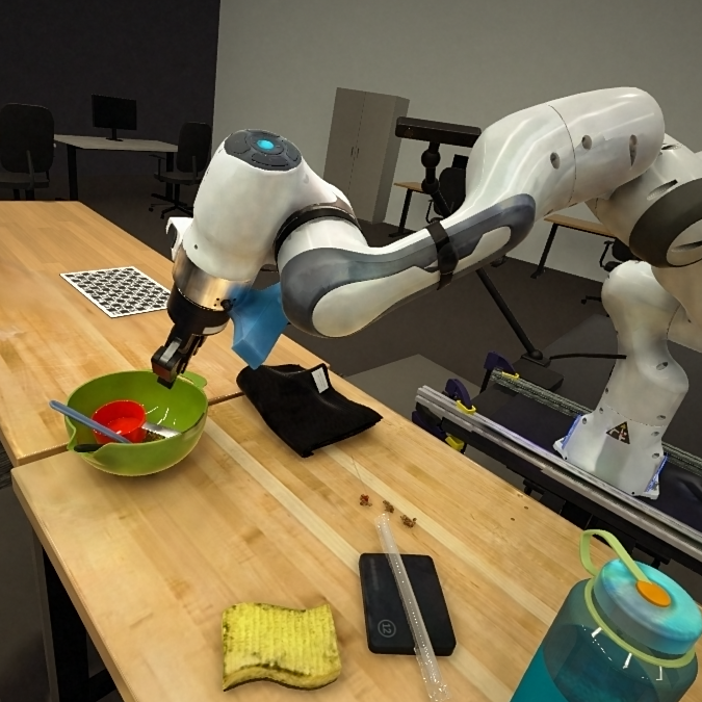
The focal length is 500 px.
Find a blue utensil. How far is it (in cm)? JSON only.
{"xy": [87, 422], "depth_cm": 65.0}
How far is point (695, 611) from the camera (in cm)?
36.1
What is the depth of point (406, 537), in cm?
66.6
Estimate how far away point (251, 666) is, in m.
0.457
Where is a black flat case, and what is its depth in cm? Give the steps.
Position in the image: (389, 613)
Endpoints: (380, 553), (392, 654)
Size in pixels = √((392 - 380)² + (654 - 553)²) = 102 px
True size ≈ 11.6 cm
Depth = focal length · true size / size in pixels = 500 · 11.6 / 102 = 56.9 cm
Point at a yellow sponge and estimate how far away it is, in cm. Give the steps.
Position in the image: (264, 640)
Endpoints: (222, 647), (337, 645)
Size in pixels = √((337 - 222)² + (647 - 645)²) = 115 px
True size ≈ 11.1 cm
Depth = focal length · true size / size in pixels = 500 · 11.1 / 115 = 48.3 cm
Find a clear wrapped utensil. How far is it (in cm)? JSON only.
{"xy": [439, 687], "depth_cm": 46.9}
